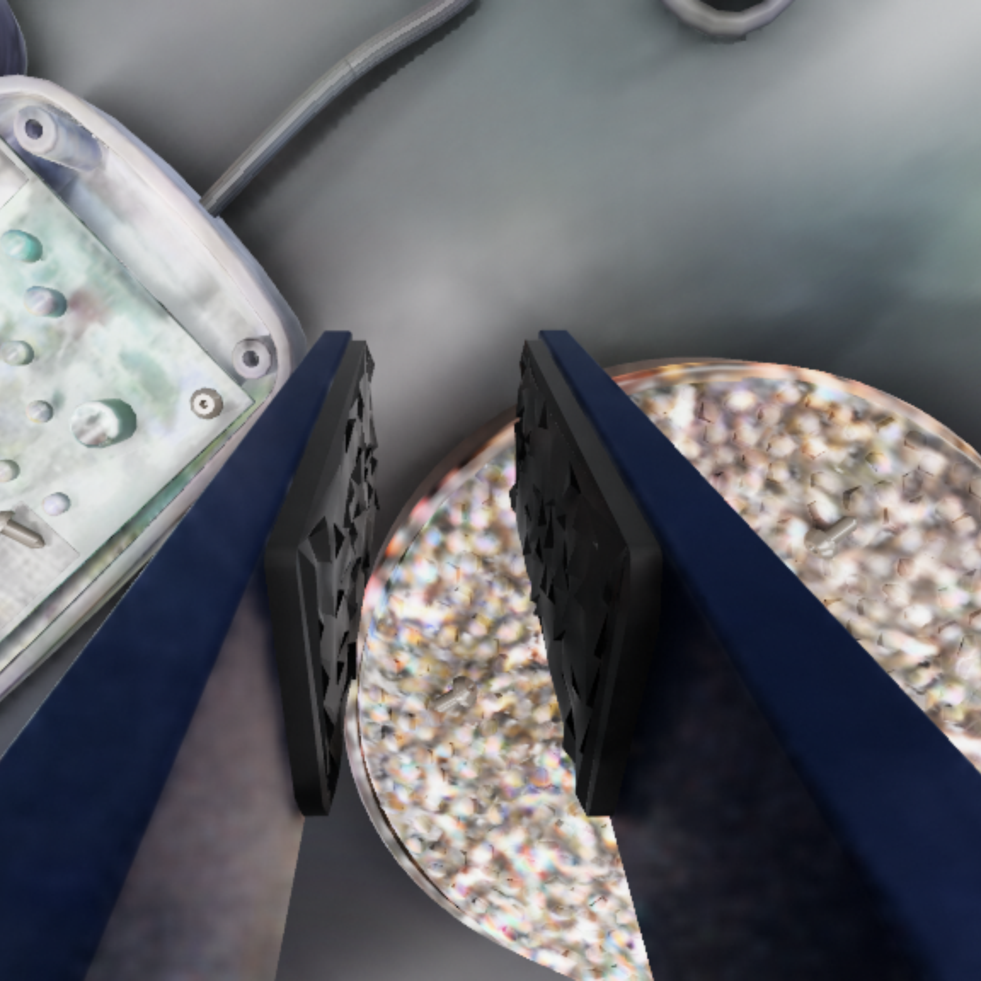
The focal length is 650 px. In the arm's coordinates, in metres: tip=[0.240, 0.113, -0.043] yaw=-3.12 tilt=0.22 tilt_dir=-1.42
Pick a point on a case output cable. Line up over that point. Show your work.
Case output cable: pixel (416, 19)
Spot straight below the gripper: (446, 389)
Offset right in the image ≈ -0.006 m
Offset up in the image ≈ 0.062 m
Image right, in the arm's axes = (cos(yaw), sin(yaw)) = (cos(-3.12), sin(-3.12)) = (-1.000, -0.022)
Image up, in the arm's axes = (-sin(yaw), cos(yaw)) = (0.022, -1.000)
Move = offset right · image right + offset up · image up = -0.006 · (-1.000, -0.022) + 0.062 · (0.022, -1.000) = (0.007, -0.062) m
Target = tip + move = (0.240, 0.113) + (0.007, -0.062) = (0.247, 0.051) m
Length of the move = √(0.007² + (-0.062)²) = 0.062 m
Lined up to begin with (within 0.02 m)? 0.062 ≥ 0.02, so no
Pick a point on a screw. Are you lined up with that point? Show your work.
Screw: pixel (842, 528)
Spot straight below the gripper: (446, 389)
Offset right in the image ≈ 0.065 m
Offset up in the image ≈ -0.018 m
Image right, in the arm's axes = (cos(yaw), sin(yaw)) = (cos(-3.12), sin(-3.12)) = (-1.000, -0.022)
Image up, in the arm's axes = (-sin(yaw), cos(yaw)) = (0.022, -1.000)
Move = offset right · image right + offset up · image up = 0.065 · (-1.000, -0.022) + (-0.018) · (0.022, -1.000) = (-0.065, 0.017) m
Target = tip + move = (0.240, 0.113) + (-0.065, 0.017) = (0.175, 0.130) m
Length of the move = √((-0.065)² + 0.017²) = 0.067 m
Lined up (within 0.02 m)? 0.067 ≥ 0.02, so no
